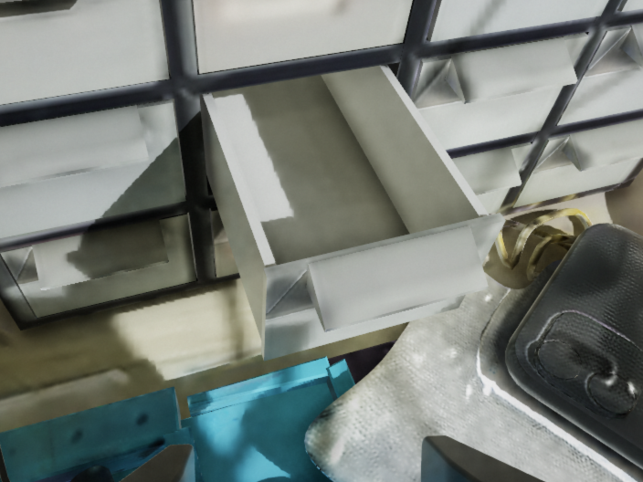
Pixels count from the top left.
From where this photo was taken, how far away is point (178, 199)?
14.4 centimetres

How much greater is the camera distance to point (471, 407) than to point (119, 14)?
4.6 centimetres

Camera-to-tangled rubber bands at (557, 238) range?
19.4 centimetres

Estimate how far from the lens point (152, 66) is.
11.4 centimetres

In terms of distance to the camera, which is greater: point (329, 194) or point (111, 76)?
Point (329, 194)

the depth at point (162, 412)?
13.8 centimetres

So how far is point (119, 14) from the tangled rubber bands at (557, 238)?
15.0 centimetres

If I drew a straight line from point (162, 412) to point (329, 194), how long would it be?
6.7 centimetres

